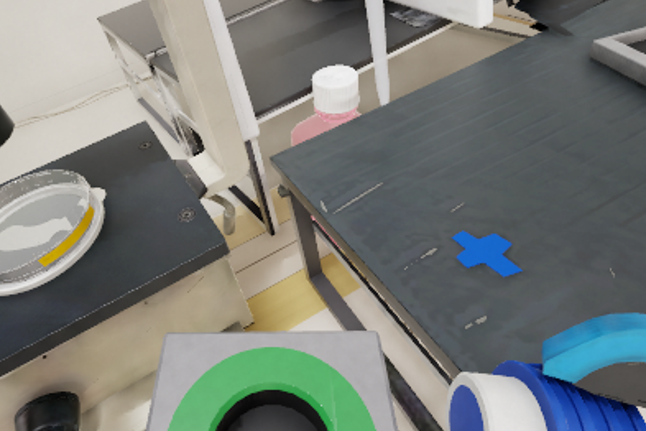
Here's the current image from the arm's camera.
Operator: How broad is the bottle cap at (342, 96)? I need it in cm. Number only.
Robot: 3.9
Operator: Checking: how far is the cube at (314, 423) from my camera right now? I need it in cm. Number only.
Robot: 12.1
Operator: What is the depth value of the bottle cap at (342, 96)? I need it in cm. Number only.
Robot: 33.8
